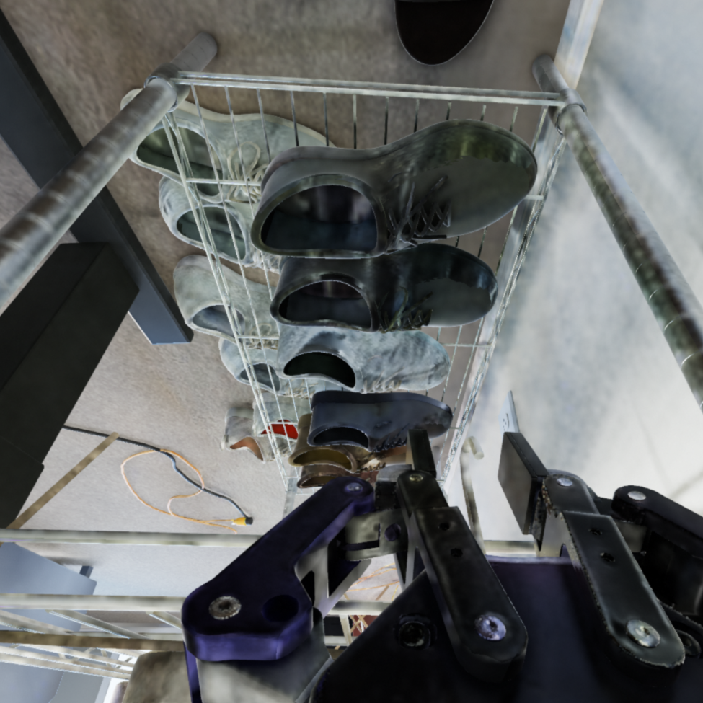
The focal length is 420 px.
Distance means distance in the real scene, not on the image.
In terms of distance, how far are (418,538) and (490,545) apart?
5.9 centimetres

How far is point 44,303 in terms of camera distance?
594 mm

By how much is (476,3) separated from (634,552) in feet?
1.79

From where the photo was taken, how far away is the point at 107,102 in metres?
0.60

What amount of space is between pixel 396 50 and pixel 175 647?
1.938 ft

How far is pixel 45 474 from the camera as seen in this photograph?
144.1 centimetres

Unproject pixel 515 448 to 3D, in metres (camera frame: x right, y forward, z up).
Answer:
(0.060, 0.145, -0.036)

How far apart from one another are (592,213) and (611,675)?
0.44 m

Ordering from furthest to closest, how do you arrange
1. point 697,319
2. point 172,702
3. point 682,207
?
point 682,207 → point 697,319 → point 172,702

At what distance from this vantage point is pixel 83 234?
681 mm

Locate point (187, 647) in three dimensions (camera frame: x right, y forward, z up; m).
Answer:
(-0.029, 0.073, -0.053)

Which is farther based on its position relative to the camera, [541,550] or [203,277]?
[203,277]

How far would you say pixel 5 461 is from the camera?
19.01 inches

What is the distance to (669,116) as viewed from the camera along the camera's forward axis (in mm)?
298

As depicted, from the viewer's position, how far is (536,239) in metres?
0.57

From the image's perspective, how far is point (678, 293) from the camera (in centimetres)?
22.4

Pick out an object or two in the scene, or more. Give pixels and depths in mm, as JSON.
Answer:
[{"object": "dark shoe", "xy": [334, 220], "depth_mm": 477}]

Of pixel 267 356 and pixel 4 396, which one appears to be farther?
pixel 267 356
